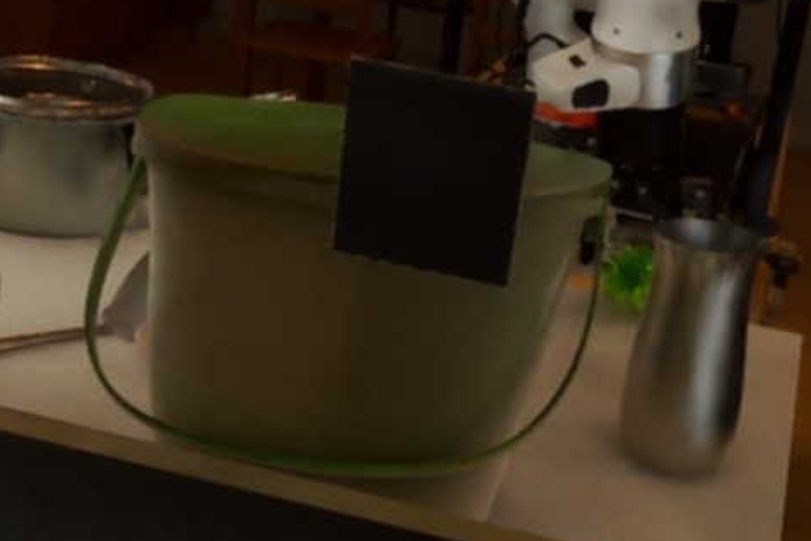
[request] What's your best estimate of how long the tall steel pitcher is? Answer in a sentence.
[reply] The maximum extent of the tall steel pitcher is roughly 0.176 meters.
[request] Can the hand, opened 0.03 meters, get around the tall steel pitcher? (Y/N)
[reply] N
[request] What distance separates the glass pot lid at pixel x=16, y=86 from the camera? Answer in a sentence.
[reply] The z-distance from the camera to the glass pot lid at pixel x=16, y=86 is 1.215 meters.
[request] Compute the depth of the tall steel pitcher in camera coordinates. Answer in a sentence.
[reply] The z-distance from the camera to the tall steel pitcher is 0.920 meters.
